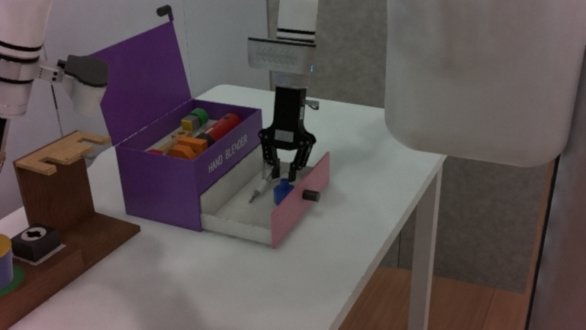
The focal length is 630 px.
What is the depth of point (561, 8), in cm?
53.7
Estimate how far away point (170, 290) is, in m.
0.829
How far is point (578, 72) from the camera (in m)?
0.574
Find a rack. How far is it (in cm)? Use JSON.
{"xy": [46, 181], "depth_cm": 89.5}
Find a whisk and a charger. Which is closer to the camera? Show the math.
Whisk: pixel (262, 184), depth ≈ 103.0 cm
Charger: pixel (24, 246), depth ≈ 81.6 cm
Comparison: 81.6 < 103.0
Closer: charger
